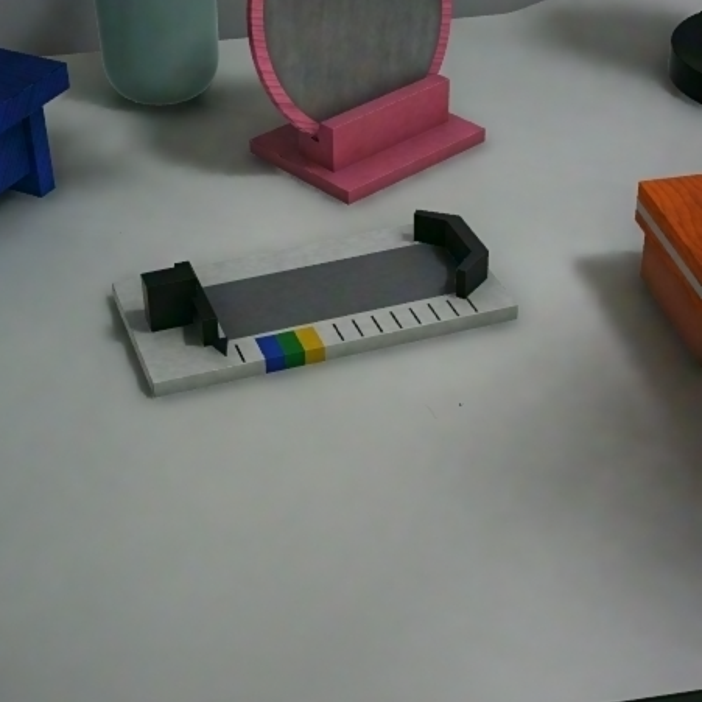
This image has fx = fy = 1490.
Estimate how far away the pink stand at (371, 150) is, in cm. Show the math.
True size ≈ 4.4 cm
Edge pixels: (357, 107), (384, 188)
Size in the image = √((384 − 357)² + (188 − 107)²) = 85 px
Depth = focal length × true size / size in the image = 1490 × 4.4 / 85 = 77.1 cm
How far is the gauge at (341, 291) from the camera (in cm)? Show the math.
True size ≈ 16.3 cm
Edge pixels: (131, 338), (488, 260)
Size in the image = √((488 − 131)² + (338 − 260)²) = 365 px
Depth = focal length × true size / size in the image = 1490 × 16.3 / 365 = 66.5 cm
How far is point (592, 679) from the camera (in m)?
0.499
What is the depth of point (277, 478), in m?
0.589
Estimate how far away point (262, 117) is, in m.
0.845
